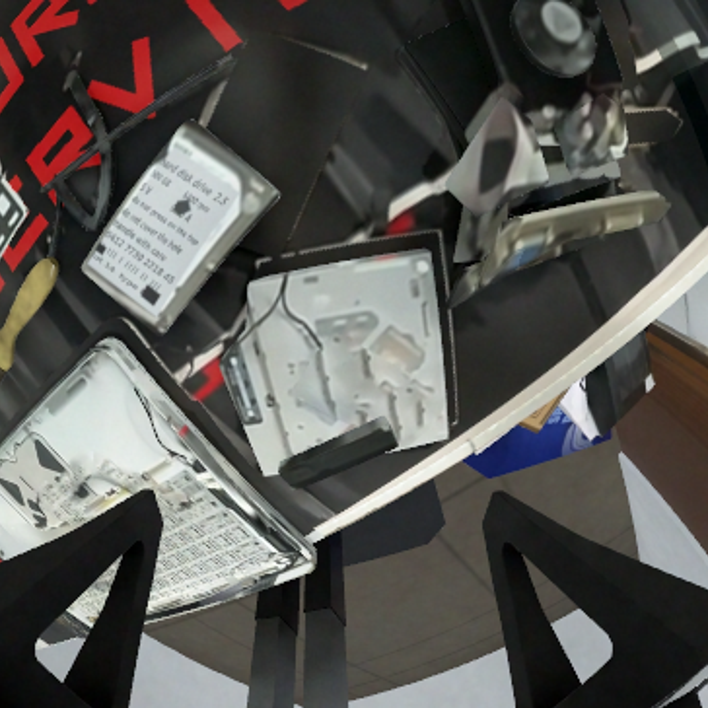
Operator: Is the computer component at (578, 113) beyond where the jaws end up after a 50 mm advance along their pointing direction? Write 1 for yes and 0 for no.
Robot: 1
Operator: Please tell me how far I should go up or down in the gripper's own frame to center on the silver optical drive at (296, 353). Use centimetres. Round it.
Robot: down 1 cm
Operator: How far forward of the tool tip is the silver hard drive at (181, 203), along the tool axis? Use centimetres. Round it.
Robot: roughly 14 cm
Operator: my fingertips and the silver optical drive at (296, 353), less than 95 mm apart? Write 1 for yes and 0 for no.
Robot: 0
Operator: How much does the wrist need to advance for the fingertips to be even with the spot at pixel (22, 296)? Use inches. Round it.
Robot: roughly 5 in
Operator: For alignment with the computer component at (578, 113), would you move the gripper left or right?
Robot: right
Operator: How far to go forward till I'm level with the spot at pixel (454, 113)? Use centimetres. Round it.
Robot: roughly 12 cm
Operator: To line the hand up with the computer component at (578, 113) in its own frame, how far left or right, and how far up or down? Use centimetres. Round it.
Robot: right 13 cm; up 13 cm
